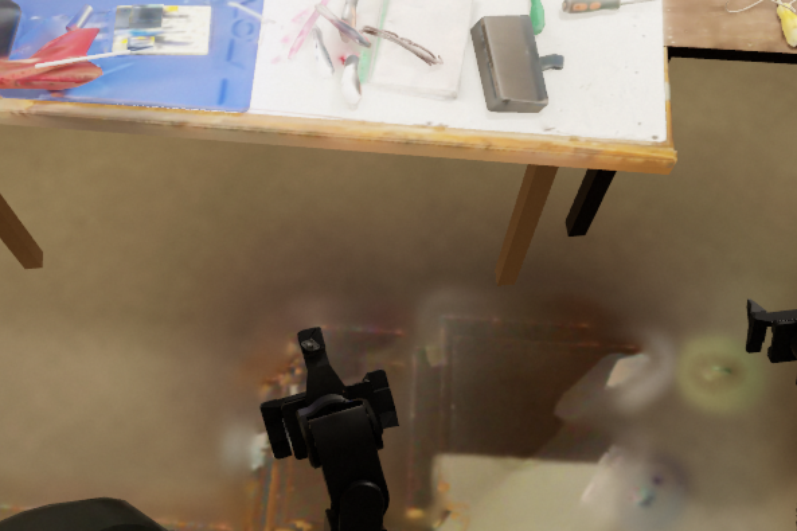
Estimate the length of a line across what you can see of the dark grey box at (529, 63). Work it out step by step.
Real size ≈ 14.0 cm
Opposite edges: (477, 63), (564, 63)
Size in pixels = 564 - 477 = 87 px
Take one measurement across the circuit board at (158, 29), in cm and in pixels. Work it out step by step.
Real size ≈ 15.5 cm
Opposite edges: (114, 29), (209, 29)
Size in pixels = 209 - 114 = 95 px
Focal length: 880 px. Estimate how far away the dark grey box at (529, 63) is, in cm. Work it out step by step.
Distance = focal length * real size / size in pixels = 880 * 14.0 / 87 = 141.6 cm
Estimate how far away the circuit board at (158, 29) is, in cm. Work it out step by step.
Distance = focal length * real size / size in pixels = 880 * 15.5 / 95 = 143.6 cm
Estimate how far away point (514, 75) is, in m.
1.378
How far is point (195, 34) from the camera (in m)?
1.433
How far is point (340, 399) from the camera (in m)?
0.915
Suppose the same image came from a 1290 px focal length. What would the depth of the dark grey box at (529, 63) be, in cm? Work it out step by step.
Distance = focal length * real size / size in pixels = 1290 * 14.0 / 87 = 207.6 cm
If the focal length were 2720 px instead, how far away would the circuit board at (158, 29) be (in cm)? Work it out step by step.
Distance = focal length * real size / size in pixels = 2720 * 15.5 / 95 = 443.8 cm
